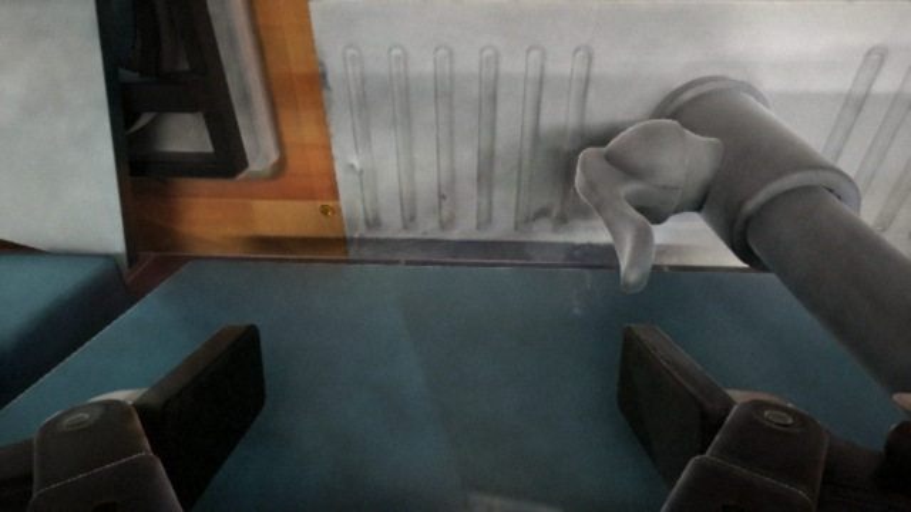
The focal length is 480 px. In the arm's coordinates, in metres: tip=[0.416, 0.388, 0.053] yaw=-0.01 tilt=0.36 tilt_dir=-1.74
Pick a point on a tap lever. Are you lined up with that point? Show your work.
Tap lever: pixel (654, 167)
Spot straight below the gripper: (462, 164)
Gap right in the picture ≈ 0.062 m
Gap up in the picture ≈ 0.028 m
Picture right, in the arm's axes = (cos(yaw), sin(yaw)) = (cos(-0.01), sin(-0.01)) = (1.000, -0.010)
Picture up, in the arm's axes = (-sin(yaw), cos(yaw)) = (0.010, 1.000)
Move = gap right · picture right + gap up · picture up = 0.062 · (1.000, -0.010) + 0.028 · (0.010, 1.000) = (0.062, 0.027) m
New position = tip + move = (0.416, 0.388) + (0.062, 0.027) = (0.478, 0.415) m
Distance to move = √(0.062² + 0.027²) = 0.068 m
Lined up (within 0.02 m)? 0.068 ≥ 0.02, so no
